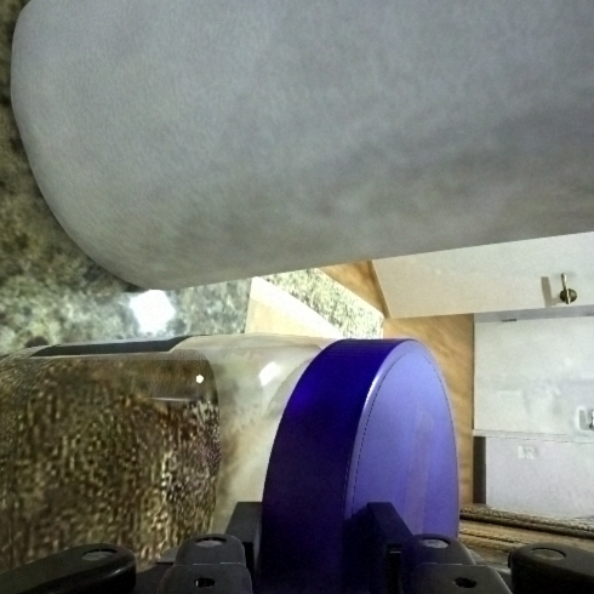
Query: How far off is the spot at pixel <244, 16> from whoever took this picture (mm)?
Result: 163
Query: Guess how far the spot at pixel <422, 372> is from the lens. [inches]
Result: 7.0
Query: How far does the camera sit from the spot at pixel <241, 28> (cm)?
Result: 16.4
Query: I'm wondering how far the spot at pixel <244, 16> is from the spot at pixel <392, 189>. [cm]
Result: 7.4
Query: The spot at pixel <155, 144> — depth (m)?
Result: 0.199
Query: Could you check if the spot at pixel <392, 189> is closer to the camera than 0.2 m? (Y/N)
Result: Y.
